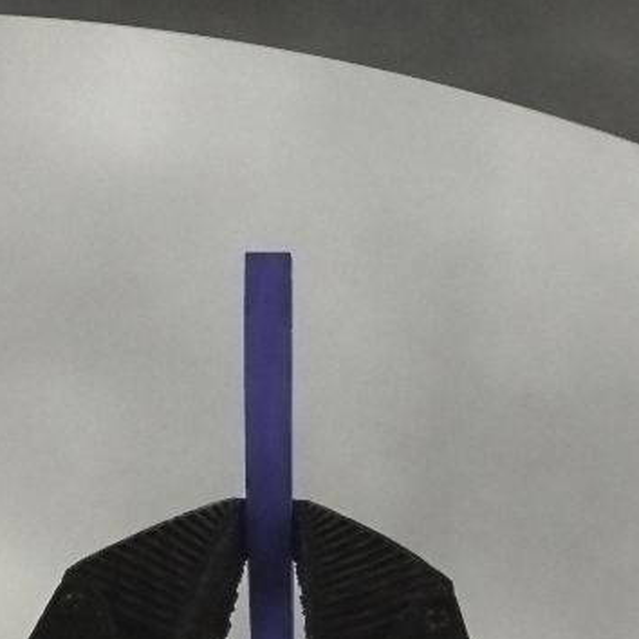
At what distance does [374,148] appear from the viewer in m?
0.242

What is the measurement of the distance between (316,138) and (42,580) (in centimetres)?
22.3

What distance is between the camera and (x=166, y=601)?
0.087 m

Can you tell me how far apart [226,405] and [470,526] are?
0.107 meters

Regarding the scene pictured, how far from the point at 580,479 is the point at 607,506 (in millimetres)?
19

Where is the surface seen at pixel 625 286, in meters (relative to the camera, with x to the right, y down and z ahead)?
(0.143, -0.013, 0.236)

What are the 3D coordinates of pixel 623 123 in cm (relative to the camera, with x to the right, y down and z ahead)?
(76.3, -46.9, 119.8)

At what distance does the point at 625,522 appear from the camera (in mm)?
212

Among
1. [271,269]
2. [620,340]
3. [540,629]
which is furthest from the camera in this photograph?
[620,340]

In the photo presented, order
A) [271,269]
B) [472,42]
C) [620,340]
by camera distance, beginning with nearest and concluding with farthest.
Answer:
[271,269] → [620,340] → [472,42]

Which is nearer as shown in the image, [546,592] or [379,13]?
[546,592]

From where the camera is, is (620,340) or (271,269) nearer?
(271,269)

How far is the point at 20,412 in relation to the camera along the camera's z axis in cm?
20.6

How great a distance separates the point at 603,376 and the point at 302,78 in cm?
19.5

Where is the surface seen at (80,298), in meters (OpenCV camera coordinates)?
(-0.099, -0.007, 0.218)

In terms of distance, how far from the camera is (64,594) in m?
0.085

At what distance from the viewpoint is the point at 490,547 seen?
20.7 centimetres

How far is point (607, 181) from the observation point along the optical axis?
0.813ft

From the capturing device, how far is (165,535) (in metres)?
0.109

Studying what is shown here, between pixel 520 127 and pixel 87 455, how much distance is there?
244 mm

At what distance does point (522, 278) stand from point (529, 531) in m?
0.107

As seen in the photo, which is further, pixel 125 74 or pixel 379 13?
pixel 379 13

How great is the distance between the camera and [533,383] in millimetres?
223
